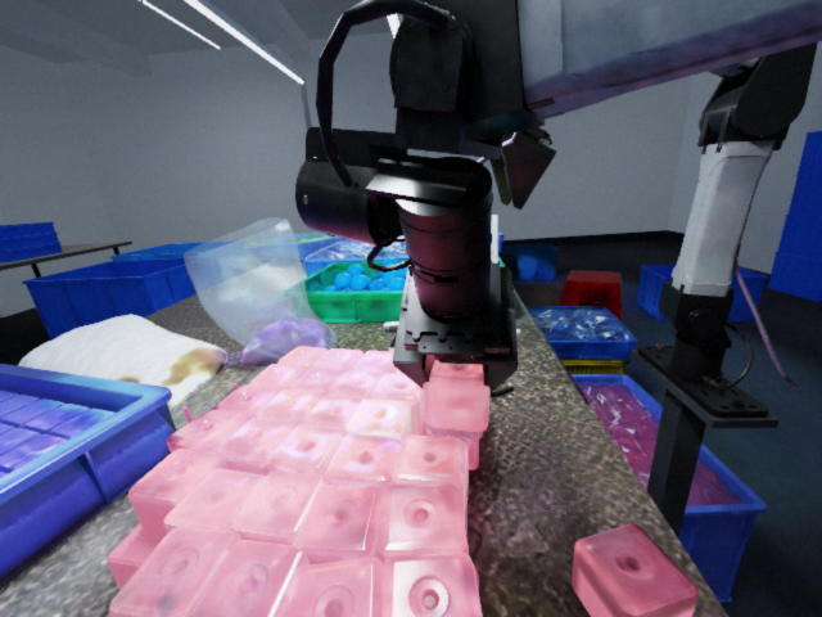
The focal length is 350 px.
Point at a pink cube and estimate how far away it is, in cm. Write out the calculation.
Location: (378, 453)
Edge pixels: (332, 457), (395, 463)
Apparent size = sqrt((395 - 332)**2 + (463 - 457)**2) = 63 px
Physical size ~ 5.5 cm
Distance = focal length * physical size / apparent size = 350 * 5.5 / 63 = 30.6 cm
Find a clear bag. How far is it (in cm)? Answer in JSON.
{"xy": [249, 259], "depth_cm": 66.2}
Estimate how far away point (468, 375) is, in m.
0.310
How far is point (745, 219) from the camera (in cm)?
45.4
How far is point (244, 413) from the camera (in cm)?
38.0
